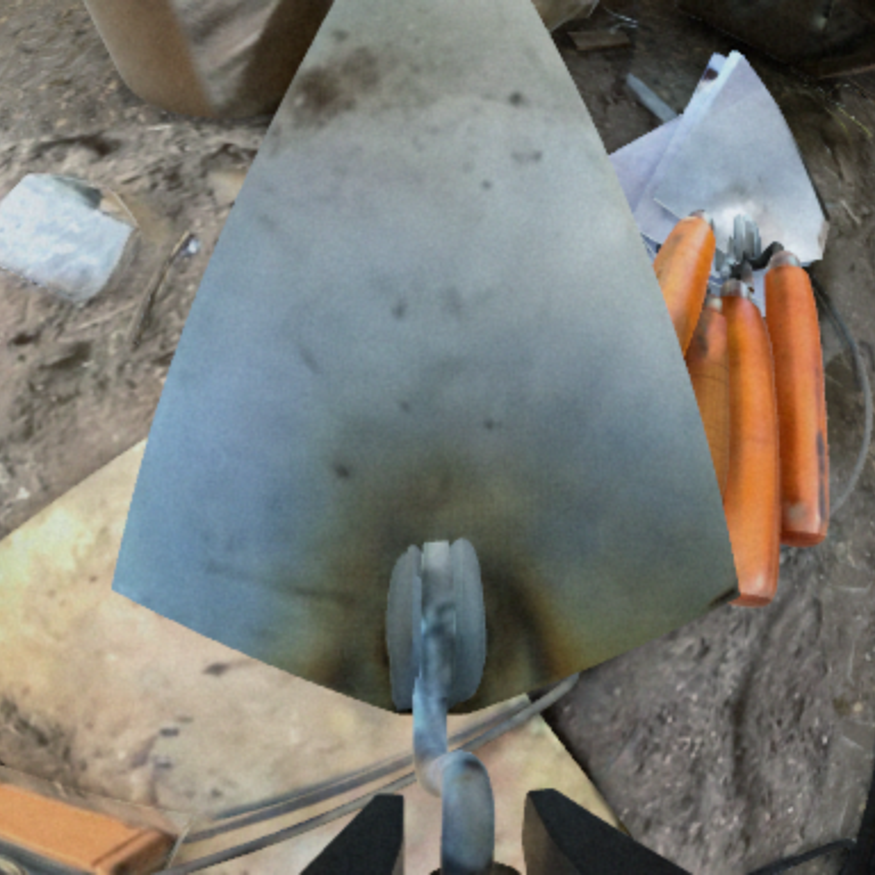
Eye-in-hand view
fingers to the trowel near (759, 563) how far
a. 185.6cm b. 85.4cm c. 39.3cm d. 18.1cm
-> d
